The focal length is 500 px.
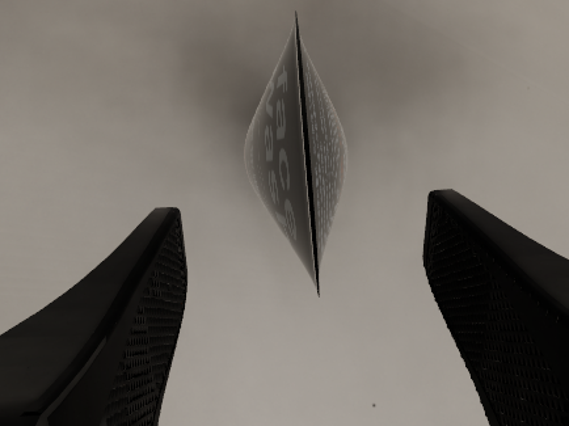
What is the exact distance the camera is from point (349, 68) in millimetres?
256

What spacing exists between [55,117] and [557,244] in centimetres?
27.0

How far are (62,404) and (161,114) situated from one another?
215 millimetres

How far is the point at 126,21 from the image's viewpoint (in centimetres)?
25.2

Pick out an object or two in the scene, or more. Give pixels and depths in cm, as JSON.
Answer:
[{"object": "dark gray squeeze tube", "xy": [289, 152], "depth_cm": 14.8}]

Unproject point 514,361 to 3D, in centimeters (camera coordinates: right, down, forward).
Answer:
(3.7, 2.2, 8.5)

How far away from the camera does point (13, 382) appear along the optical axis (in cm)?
6.1

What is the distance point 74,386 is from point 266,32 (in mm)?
225

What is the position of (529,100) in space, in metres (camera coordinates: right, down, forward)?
(0.131, -0.062, 0.260)

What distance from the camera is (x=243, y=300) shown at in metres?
0.267

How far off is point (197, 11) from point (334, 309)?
0.172 metres

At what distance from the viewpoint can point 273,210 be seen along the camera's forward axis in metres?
0.174

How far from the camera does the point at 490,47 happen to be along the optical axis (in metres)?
0.257

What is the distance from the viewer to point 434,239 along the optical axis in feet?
0.381

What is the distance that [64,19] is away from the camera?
9.88 inches
